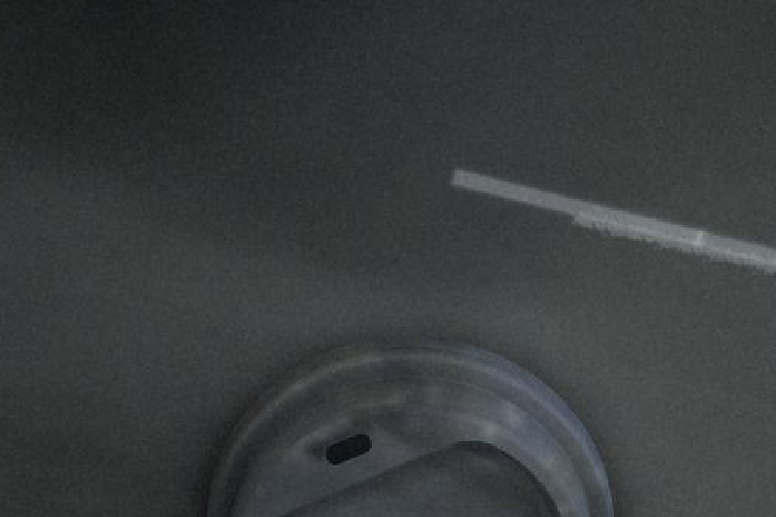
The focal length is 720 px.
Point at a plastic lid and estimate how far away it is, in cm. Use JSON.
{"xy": [466, 516], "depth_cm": 15.0}
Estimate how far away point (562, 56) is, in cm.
14.4
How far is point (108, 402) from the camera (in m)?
0.159
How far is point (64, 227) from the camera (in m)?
0.151
